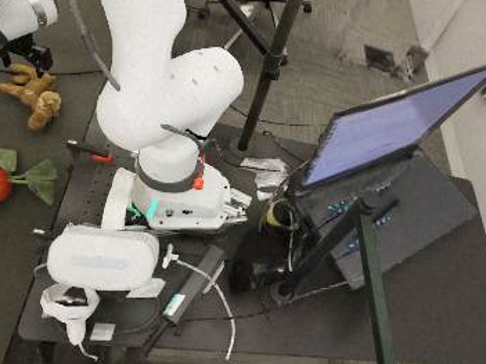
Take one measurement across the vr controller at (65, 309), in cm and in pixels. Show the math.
Real span: about 8.8 cm
Edges: (41, 299), (86, 318)
Span in pixels = sqrt((86 - 41)^2 + (318 - 299)^2) = 49 px
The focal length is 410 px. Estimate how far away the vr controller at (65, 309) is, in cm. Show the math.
Depth = focal length * real span / span in pixels = 410 * 8.8 / 49 = 73.6 cm
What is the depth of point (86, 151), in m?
0.945
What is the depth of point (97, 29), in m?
1.366
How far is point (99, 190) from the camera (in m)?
0.927
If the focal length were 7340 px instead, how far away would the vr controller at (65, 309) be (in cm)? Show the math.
Depth = focal length * real span / span in pixels = 7340 * 8.8 / 49 = 1318.2 cm
